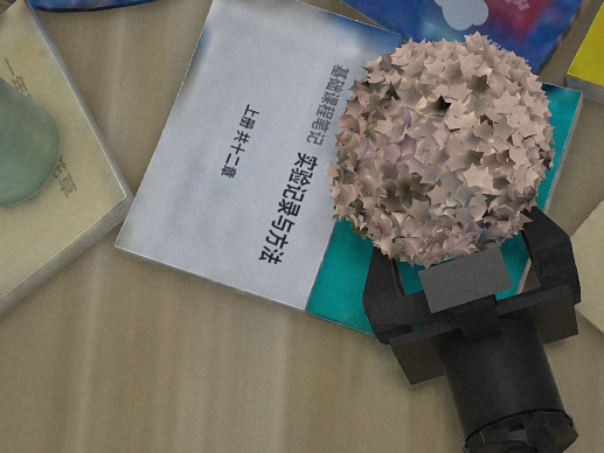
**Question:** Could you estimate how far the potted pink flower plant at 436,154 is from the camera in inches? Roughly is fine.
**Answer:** 27

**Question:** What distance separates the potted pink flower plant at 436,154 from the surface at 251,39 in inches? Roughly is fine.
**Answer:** 11

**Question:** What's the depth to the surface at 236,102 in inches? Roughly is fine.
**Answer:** 36

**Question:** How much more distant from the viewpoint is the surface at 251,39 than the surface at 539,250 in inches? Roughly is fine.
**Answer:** 8

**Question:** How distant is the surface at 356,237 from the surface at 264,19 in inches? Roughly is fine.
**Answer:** 7

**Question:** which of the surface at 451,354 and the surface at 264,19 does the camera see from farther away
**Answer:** surface at 264,19

